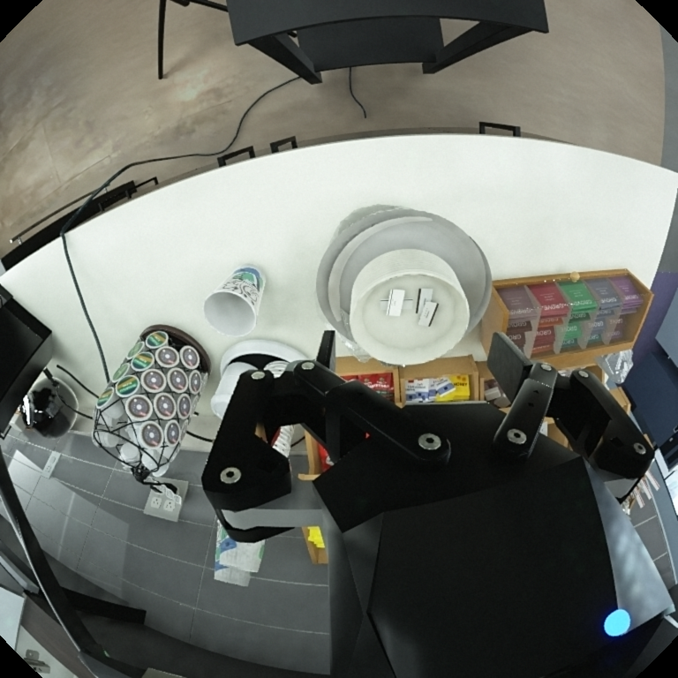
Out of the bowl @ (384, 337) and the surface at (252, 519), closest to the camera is the surface at (252, 519).
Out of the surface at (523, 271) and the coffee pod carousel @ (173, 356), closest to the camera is the surface at (523, 271).
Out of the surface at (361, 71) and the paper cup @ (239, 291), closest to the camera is the paper cup @ (239, 291).
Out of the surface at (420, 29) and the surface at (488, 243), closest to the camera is the surface at (488, 243).
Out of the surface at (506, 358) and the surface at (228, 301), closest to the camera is the surface at (506, 358).
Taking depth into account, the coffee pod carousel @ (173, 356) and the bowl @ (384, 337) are 41.1 cm apart.
